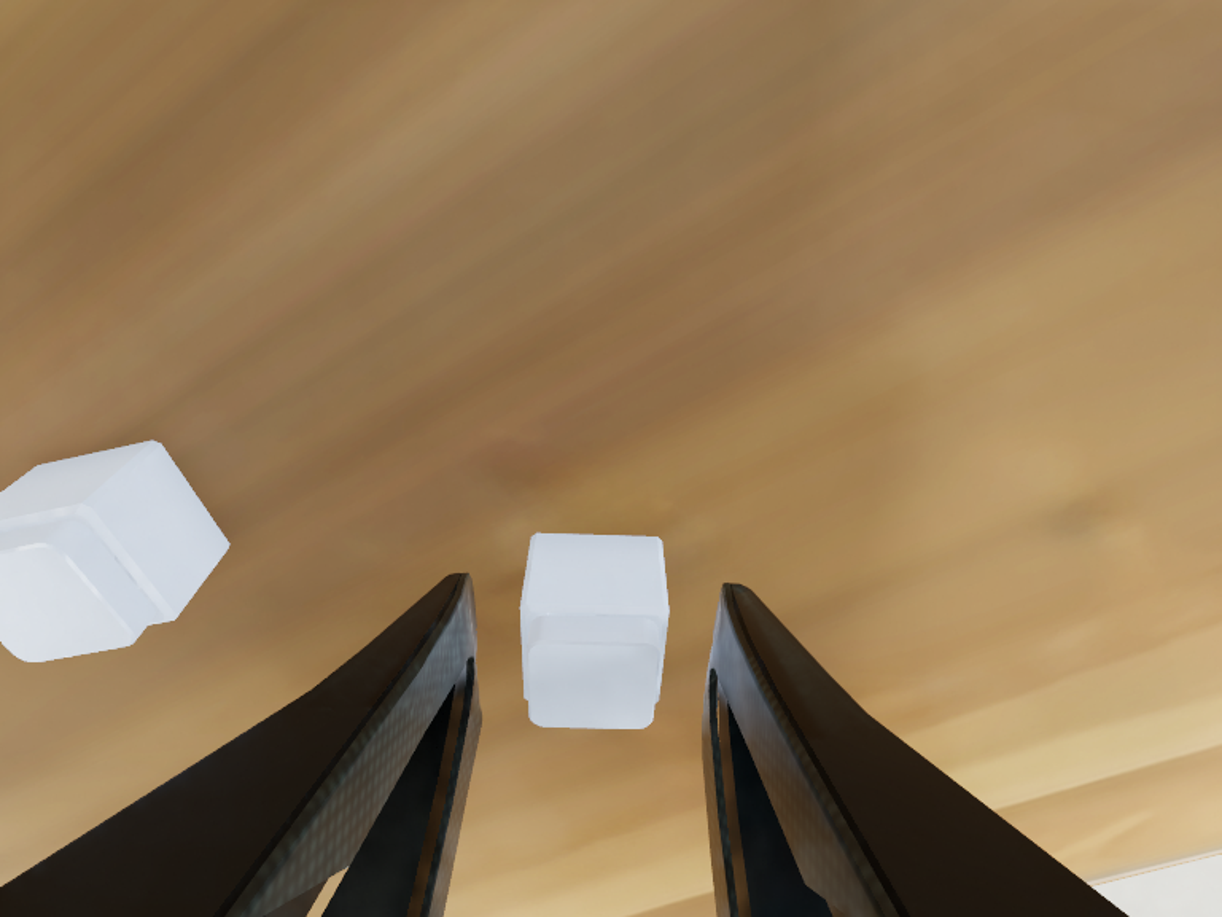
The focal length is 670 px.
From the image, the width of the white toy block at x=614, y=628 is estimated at 0.8 in.
